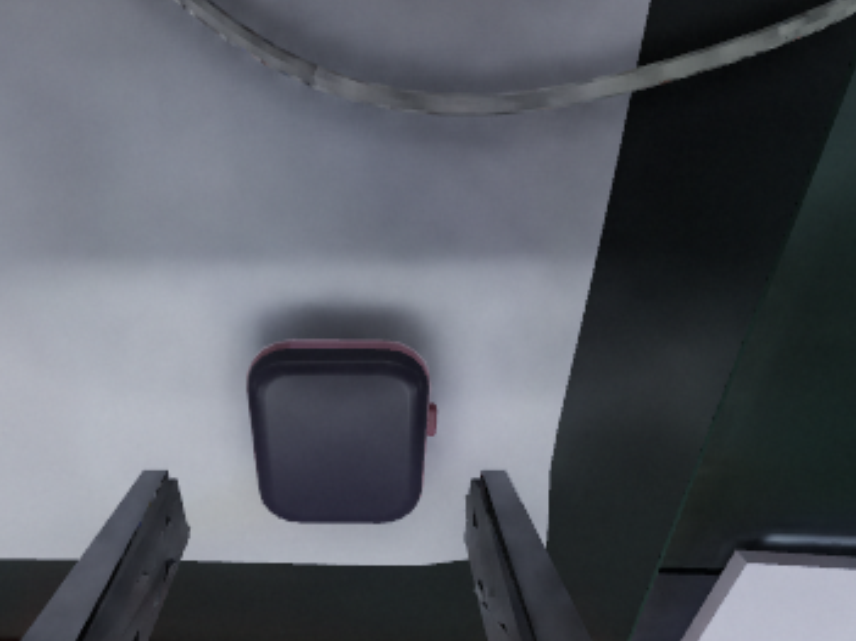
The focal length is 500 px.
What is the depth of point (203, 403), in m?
0.115
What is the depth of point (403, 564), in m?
0.136
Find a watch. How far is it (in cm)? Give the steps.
Position in the image: (349, 400)
Endpoints: (251, 431), (435, 431)
Size in pixels = 435 − 251 = 184 px
Real size ≈ 3.9 cm
Depth = focal length × real size / size in pixels = 500 × 3.9 / 184 = 10.6 cm
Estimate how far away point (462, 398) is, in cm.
11.4
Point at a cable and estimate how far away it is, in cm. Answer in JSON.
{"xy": [393, 96], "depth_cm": 8.2}
